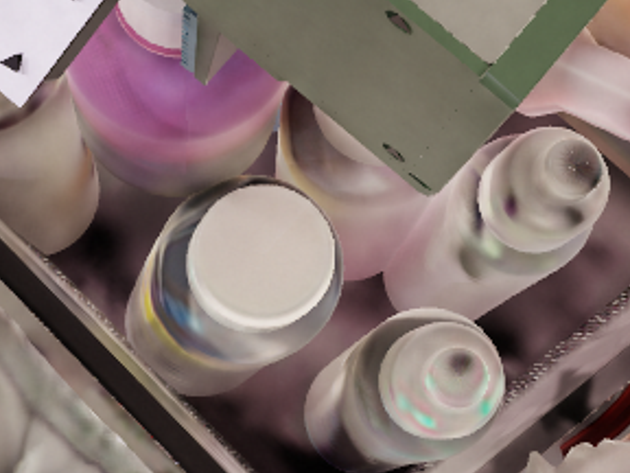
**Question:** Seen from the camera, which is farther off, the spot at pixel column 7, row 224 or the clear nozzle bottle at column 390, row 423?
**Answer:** the spot at pixel column 7, row 224

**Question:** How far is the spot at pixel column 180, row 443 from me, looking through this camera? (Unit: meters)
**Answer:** 0.48 m

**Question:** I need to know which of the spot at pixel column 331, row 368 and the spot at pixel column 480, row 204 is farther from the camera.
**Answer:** the spot at pixel column 331, row 368

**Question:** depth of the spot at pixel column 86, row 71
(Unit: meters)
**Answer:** 0.40 m

